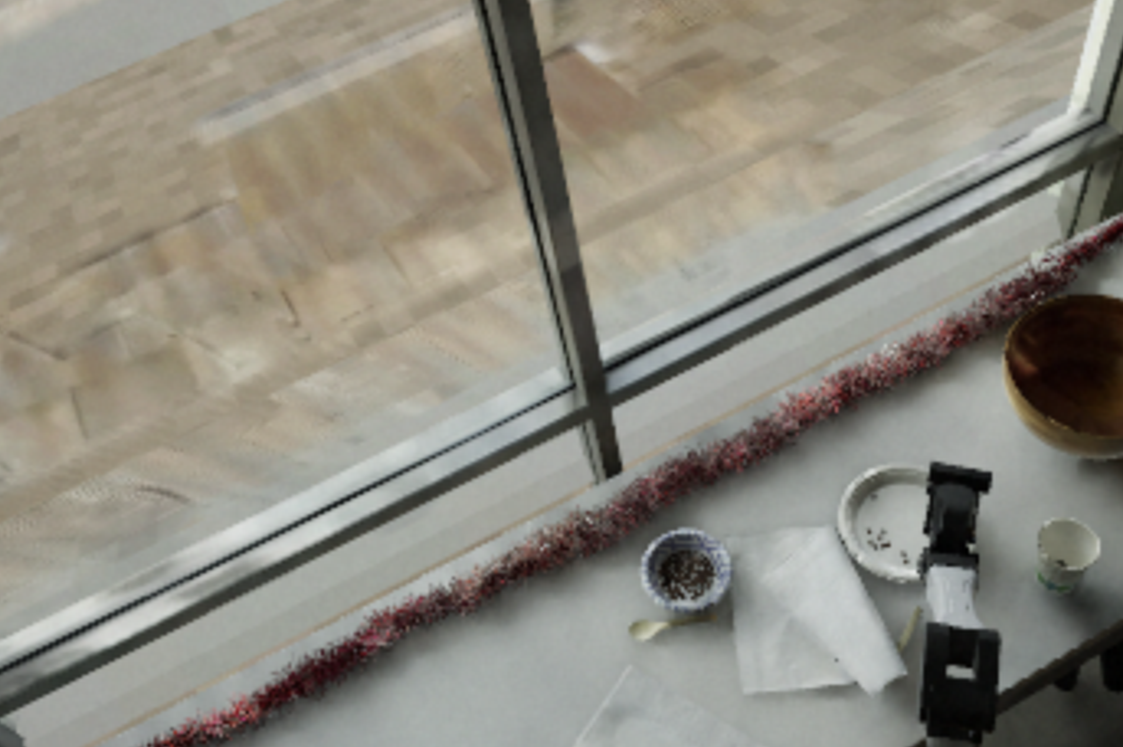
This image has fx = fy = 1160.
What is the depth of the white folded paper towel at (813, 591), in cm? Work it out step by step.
True size ≈ 26.8 cm
Endpoints: (807, 527), (823, 684)
Size in the image = √((823 − 807)² + (684 − 527)²) = 158 px
Depth = focal length × true size ÷ size in the image = 1160 × 26.8 ÷ 158 = 196.8 cm
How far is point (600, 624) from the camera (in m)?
1.928
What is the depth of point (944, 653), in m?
1.454
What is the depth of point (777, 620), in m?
1.887
